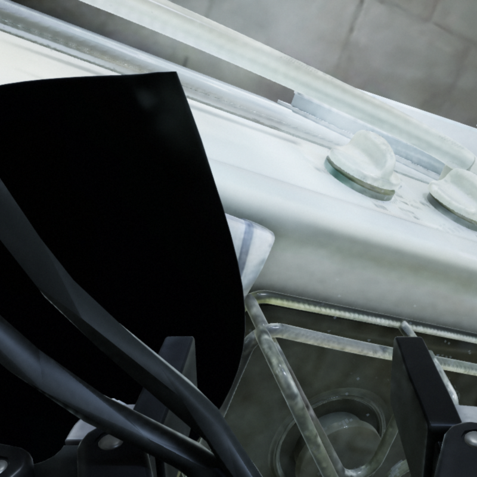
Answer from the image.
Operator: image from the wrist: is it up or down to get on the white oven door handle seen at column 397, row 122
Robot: up
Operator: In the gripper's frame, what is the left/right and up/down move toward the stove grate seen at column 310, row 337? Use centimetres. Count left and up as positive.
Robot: -0.8, -5.7
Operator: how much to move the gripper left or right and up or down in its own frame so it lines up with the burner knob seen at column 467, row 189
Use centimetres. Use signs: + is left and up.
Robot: -12.3, -1.7
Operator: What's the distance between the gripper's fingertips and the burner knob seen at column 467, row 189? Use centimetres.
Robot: 28.4
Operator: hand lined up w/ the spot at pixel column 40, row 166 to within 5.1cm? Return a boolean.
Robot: false
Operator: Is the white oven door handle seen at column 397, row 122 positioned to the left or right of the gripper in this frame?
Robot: right
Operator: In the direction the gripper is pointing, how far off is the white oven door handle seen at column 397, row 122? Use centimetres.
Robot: 31.0
